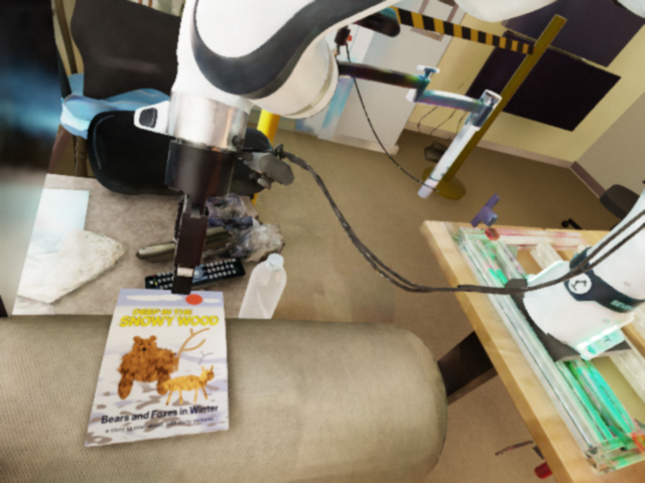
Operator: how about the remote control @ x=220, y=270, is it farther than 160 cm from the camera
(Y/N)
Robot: N
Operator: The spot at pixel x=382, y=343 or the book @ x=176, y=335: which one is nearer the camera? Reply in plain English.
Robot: Should be the book @ x=176, y=335.
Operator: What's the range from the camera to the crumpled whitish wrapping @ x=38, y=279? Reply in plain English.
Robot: Somewhere near 63.3 cm.
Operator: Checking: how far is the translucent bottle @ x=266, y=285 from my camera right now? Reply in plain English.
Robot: About 61.1 cm.
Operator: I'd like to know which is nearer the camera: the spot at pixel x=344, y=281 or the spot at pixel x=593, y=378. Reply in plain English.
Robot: The nearer one is the spot at pixel x=593, y=378.
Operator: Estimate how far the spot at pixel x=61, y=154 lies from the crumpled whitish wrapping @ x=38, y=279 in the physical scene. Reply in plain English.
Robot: Approximately 137.0 cm.
